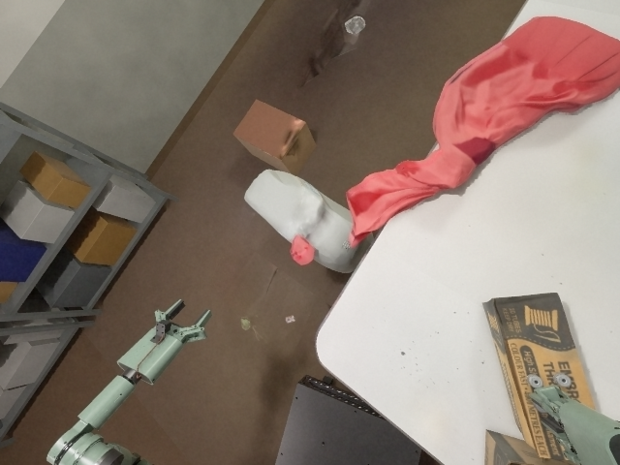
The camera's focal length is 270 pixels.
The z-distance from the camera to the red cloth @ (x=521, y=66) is 68.0 centimetres.
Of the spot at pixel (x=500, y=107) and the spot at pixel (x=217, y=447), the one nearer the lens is the spot at pixel (x=500, y=107).
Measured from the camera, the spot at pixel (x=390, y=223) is 73.8 centimetres away.
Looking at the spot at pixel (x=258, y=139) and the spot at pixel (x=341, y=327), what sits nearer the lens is the spot at pixel (x=341, y=327).
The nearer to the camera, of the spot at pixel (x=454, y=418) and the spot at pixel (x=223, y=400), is the spot at pixel (x=454, y=418).
